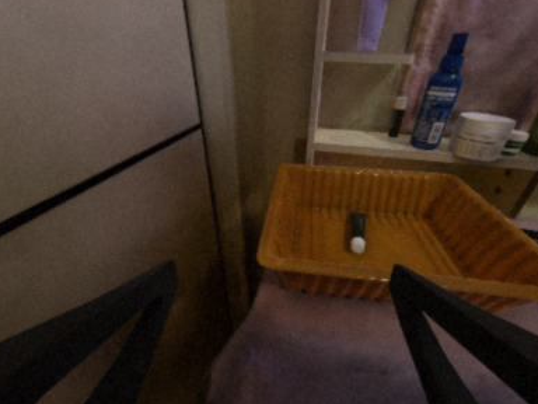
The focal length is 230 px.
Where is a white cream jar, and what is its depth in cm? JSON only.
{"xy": [481, 143], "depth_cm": 30.7}
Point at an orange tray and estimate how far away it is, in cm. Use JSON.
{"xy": [314, 237], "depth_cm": 31.1}
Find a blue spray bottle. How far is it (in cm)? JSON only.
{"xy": [432, 108], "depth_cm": 32.4}
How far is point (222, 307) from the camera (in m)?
0.670
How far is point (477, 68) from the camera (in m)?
0.344
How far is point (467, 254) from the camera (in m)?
0.280
